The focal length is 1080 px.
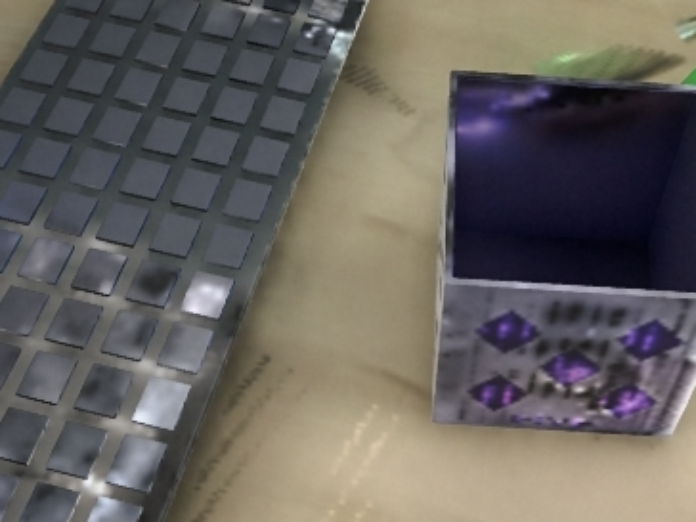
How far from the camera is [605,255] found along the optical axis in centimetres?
38.4

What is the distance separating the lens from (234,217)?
1.215ft

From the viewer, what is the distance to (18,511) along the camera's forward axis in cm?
30.9

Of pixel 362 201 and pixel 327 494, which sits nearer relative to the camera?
pixel 327 494

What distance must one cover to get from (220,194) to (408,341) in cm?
8.3

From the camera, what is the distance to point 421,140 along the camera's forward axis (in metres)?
0.420

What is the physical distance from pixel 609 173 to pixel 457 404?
9.5 cm

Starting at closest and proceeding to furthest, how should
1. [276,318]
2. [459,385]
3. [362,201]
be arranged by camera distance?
[459,385] < [276,318] < [362,201]

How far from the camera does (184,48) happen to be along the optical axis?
420mm

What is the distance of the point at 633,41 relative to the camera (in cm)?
45.3

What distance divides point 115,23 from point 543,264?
7.48 inches

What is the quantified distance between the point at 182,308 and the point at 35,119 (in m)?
0.102

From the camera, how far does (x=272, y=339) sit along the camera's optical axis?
0.366 metres

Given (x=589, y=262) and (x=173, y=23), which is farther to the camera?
(x=173, y=23)

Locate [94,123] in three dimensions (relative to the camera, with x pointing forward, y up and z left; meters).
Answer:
(0.397, 0.049, 0.091)

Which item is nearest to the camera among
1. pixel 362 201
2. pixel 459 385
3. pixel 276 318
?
pixel 459 385

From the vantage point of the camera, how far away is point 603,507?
329mm

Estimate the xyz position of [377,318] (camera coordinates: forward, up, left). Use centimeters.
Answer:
(37.1, -2.0, -1.0)

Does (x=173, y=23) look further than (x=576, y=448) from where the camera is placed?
Yes

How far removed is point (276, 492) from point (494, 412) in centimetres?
7.3

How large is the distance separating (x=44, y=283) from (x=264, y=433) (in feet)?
0.283

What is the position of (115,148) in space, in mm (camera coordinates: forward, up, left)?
(390, 40, 82)

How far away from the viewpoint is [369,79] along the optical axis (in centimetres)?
43.9
